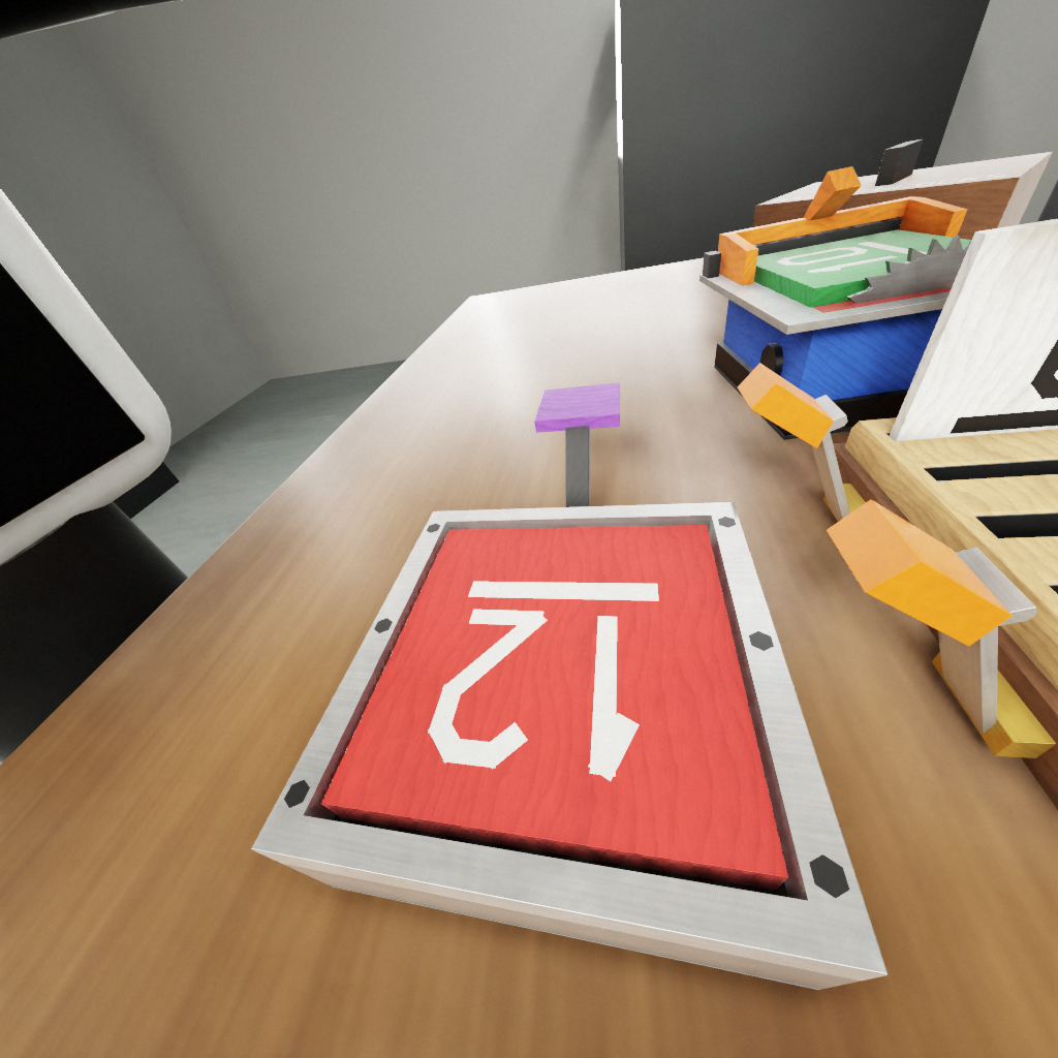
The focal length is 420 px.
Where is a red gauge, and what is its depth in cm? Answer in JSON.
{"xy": [645, 742], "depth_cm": 11.0}
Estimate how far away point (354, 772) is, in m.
0.116
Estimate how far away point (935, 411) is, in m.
0.187
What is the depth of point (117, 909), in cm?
13.8
